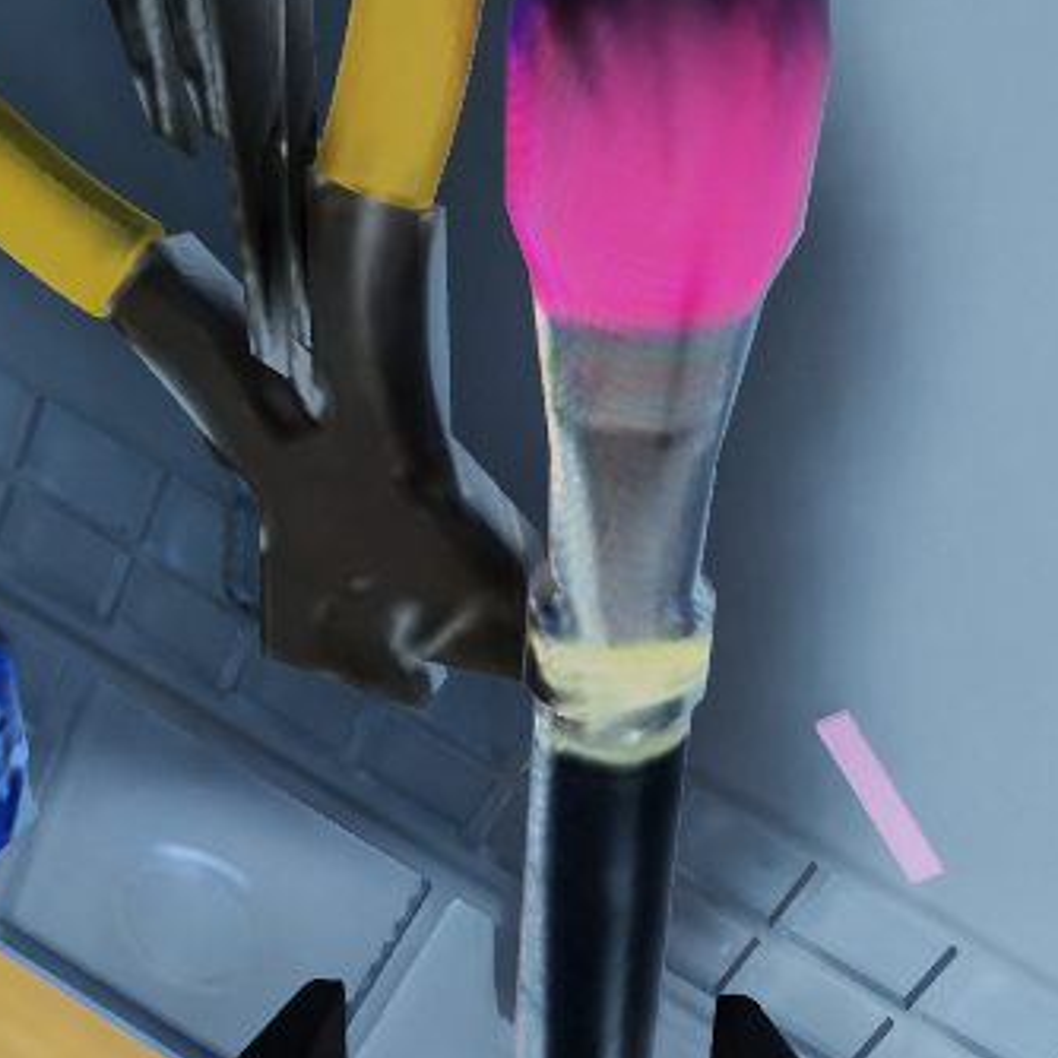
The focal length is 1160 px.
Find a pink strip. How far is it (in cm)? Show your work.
Location: (917, 866)
Opposite edges: (829, 715), (929, 877)
Size in pixels = sqrt((929 - 829)**2 + (877 - 715)**2) = 190 px
Real size ~ 1.8 cm
Depth = focal length * real size / size in pixels = 1160 * 1.8 / 190 = 11.0 cm
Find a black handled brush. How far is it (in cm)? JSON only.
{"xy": [641, 30], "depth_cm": 7.2}
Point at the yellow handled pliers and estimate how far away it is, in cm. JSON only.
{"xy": [391, 571], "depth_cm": 10.6}
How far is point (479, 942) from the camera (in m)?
0.128
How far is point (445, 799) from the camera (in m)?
0.122
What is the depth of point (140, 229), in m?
0.104
